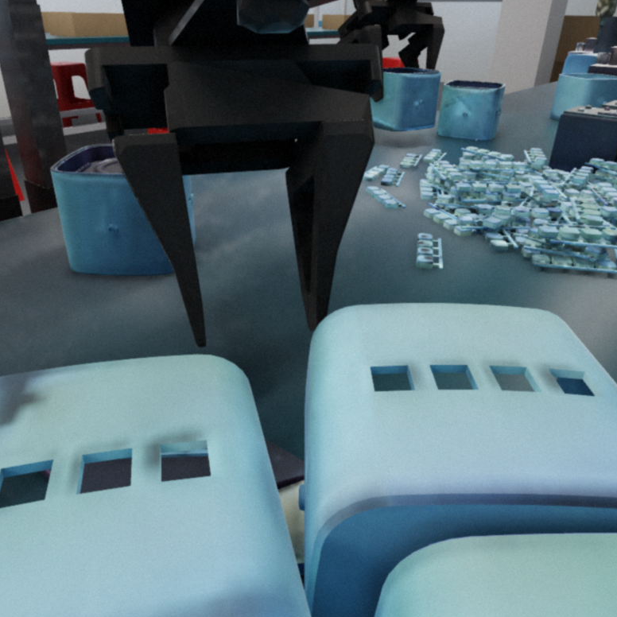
**So is the spot at (172, 540) further from the camera than 0.2 meters, would you say? Answer yes or no.**
no

**Depth of the spot at (416, 38) from the viewer?**
Roughly 0.640 meters.

**I'm wondering how far the spot at (172, 540) is from the button strip at pixel (428, 256).**
I'd say 0.290 meters.

**The blue speaker box at pixel (414, 104) vs the button strip at pixel (428, 256): is the first one farther from the camera? Answer yes or no.**
yes

**Distance, the spot at (161, 207) to the blue speaker box at pixel (414, 104)?**
Around 0.509 meters, point to point.

